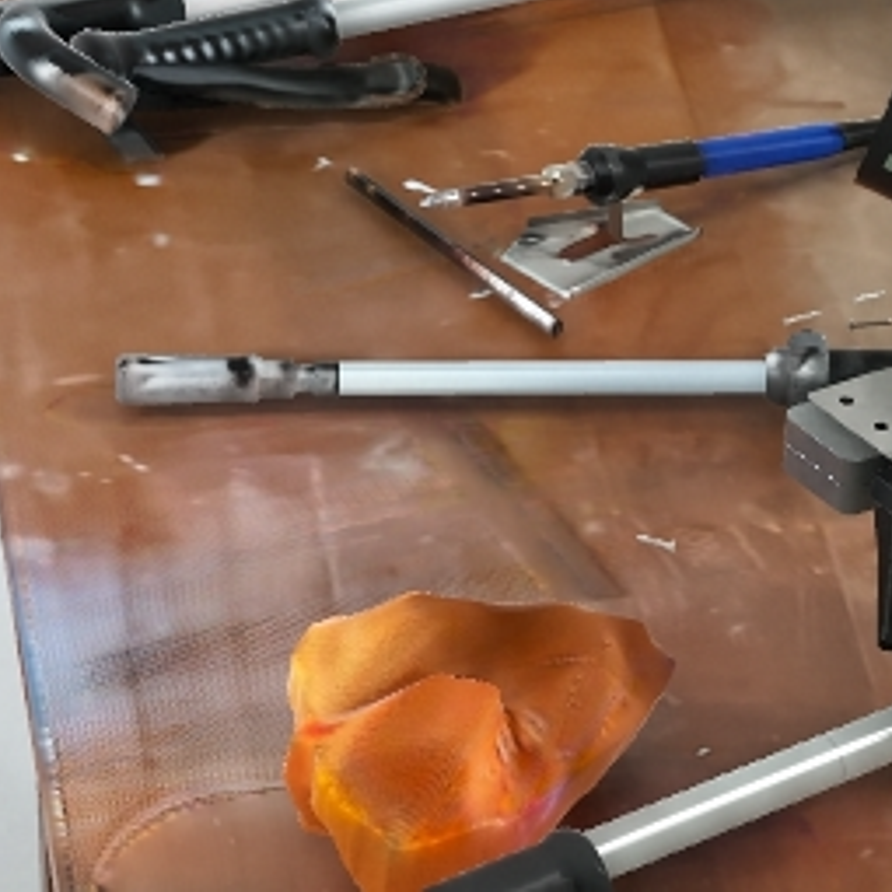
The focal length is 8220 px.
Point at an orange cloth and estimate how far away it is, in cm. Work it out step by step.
Pixel: (480, 729)
Edge pixels: (290, 736), (625, 751)
Apparent size = √((625 − 290)² + (751 − 736)²) = 335 px
Physical size ≈ 12.0 cm
Depth = focal length × physical size ÷ apparent size = 8220 × 12.0 ÷ 335 = 294.4 cm
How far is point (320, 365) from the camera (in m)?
3.140
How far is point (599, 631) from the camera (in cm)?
291.7
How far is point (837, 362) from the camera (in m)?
3.141
